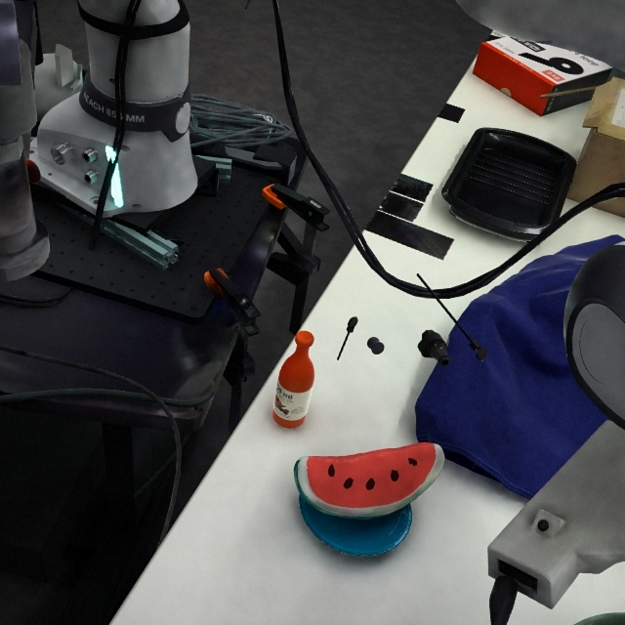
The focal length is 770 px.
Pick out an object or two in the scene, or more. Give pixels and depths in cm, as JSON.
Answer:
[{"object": "red ketchup bottle", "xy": [299, 367], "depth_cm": 67.6}, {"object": "toy watermelon slice", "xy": [391, 479], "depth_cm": 63.8}, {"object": "black ribbed tray", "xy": [507, 175], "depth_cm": 110.2}]

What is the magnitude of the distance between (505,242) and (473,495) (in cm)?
40.0

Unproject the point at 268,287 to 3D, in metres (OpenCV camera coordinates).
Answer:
(-0.117, -0.065, 2.013)

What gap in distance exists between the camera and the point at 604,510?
0.405 meters

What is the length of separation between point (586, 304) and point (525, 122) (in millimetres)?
943

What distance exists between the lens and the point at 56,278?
0.879 metres

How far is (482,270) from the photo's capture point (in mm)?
939

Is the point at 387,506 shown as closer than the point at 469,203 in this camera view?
Yes

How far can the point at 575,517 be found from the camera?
1.315 feet

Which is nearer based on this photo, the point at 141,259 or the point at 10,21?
the point at 10,21

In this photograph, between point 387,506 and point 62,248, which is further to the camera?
point 62,248

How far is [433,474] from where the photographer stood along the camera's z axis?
0.655m

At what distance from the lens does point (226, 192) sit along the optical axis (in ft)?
3.395

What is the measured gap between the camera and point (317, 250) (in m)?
2.153

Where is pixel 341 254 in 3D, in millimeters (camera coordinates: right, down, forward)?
(81, -163, 2154)

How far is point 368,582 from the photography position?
625mm

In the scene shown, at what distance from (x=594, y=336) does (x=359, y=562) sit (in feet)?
1.148

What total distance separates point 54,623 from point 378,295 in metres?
0.880
